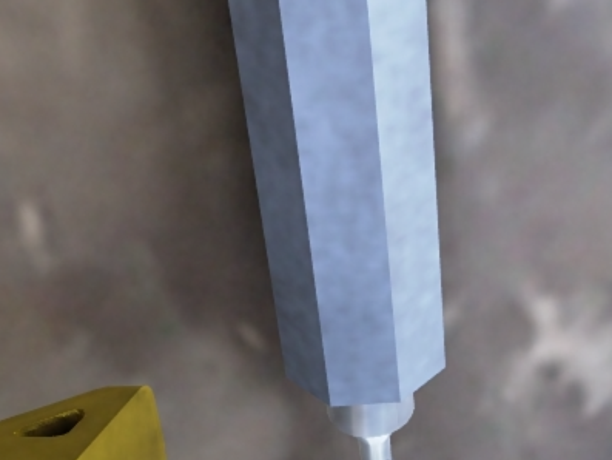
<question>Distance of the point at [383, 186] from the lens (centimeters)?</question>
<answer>11.7</answer>
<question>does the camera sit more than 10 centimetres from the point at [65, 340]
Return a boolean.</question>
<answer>true</answer>
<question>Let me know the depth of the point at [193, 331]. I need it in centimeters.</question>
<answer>16.9</answer>
